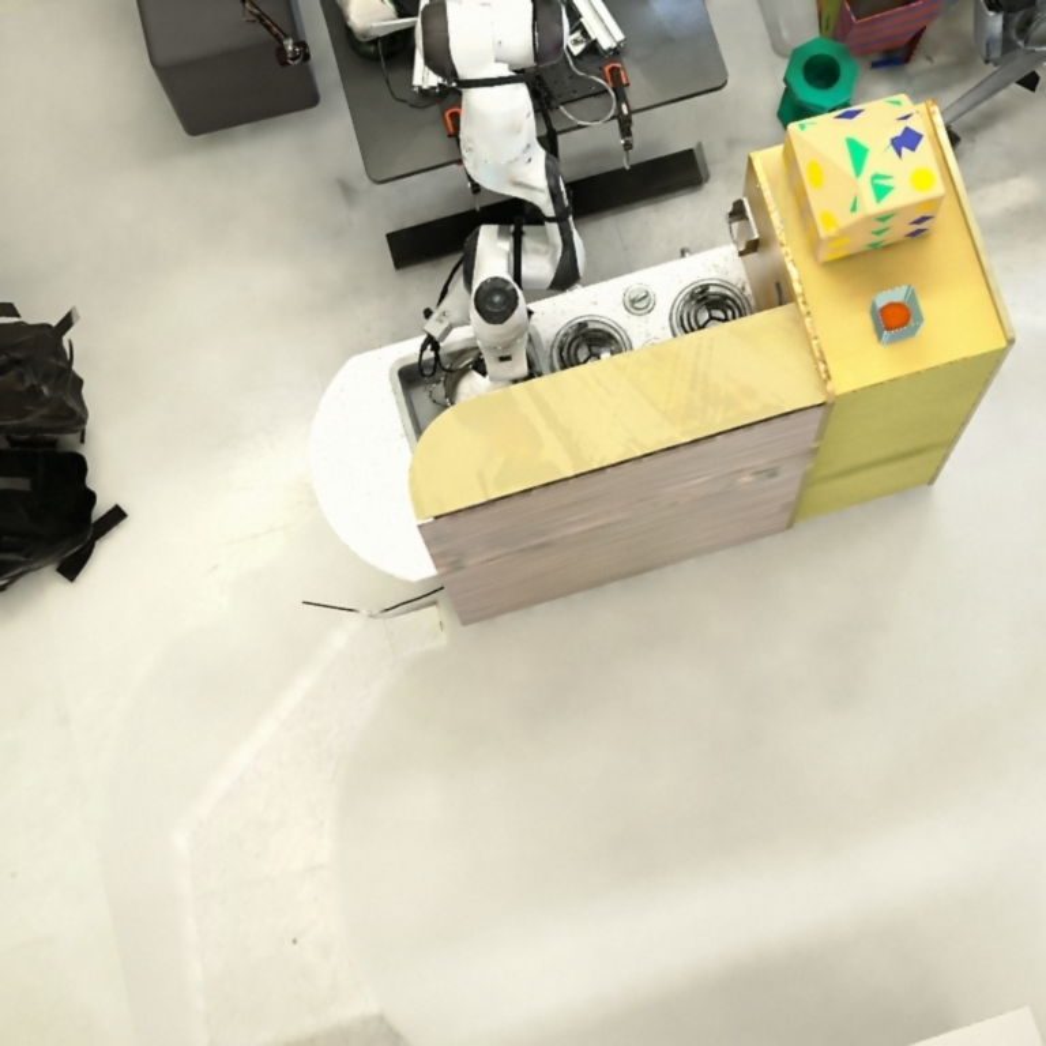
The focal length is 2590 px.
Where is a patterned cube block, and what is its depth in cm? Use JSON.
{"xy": [849, 203], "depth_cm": 361.1}
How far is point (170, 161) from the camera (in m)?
4.894
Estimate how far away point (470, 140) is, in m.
3.717
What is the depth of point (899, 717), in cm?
464.3
